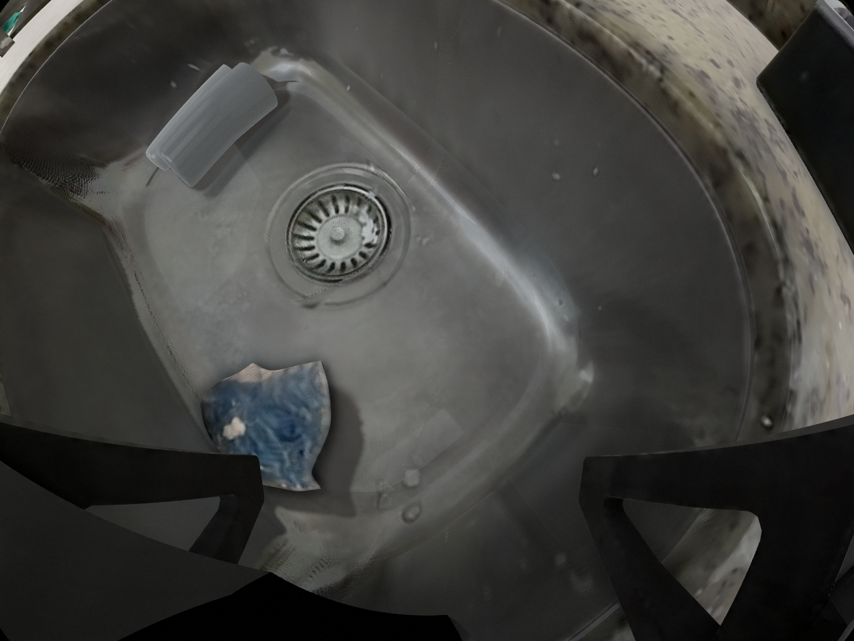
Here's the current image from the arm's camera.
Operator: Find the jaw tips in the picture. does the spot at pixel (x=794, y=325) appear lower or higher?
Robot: In the picture, the spot at pixel (x=794, y=325) appears higher than the jaw tips.
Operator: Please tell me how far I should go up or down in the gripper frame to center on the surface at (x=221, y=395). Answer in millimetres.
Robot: In the gripper's frame, the vertical correction needed to align with the surface at (x=221, y=395) is 12mm down.
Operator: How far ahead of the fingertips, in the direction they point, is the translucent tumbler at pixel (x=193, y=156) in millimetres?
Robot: In the pointing direction, the distance still to close between the jaws and the translucent tumbler at pixel (x=193, y=156) is 146mm.
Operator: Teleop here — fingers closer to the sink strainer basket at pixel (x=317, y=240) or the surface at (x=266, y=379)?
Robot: Comparing the sink strainer basket at pixel (x=317, y=240) with the surface at (x=266, y=379), the fingertips are nearer to the surface at (x=266, y=379).
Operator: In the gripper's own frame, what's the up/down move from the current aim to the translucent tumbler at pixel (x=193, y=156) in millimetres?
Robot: In the wrist view, the vertical jog that puts the tool tip in line with the translucent tumbler at pixel (x=193, y=156) is 174mm up.
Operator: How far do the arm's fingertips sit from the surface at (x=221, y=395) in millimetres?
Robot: The gap between the jaw tips and the surface at (x=221, y=395) is about 199mm.
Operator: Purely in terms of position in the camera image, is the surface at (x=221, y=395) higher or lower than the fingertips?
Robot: The surface at (x=221, y=395) is higher in the camera image.
